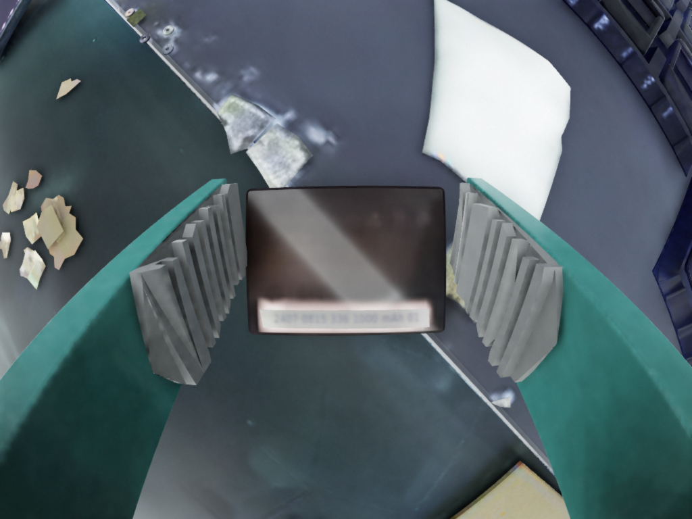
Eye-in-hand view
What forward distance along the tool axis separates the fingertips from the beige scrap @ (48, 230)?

Around 1.9 inches

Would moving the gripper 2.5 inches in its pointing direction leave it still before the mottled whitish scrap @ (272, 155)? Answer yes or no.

No

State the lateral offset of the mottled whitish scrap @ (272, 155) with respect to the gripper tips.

Left: 1.1 inches

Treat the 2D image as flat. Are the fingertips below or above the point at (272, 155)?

Below

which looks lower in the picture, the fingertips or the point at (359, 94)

The fingertips

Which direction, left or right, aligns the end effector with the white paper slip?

Right

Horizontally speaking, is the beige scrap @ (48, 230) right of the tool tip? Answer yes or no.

No

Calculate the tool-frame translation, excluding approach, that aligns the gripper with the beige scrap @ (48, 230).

Left: 6.6 inches, down: 0.8 inches

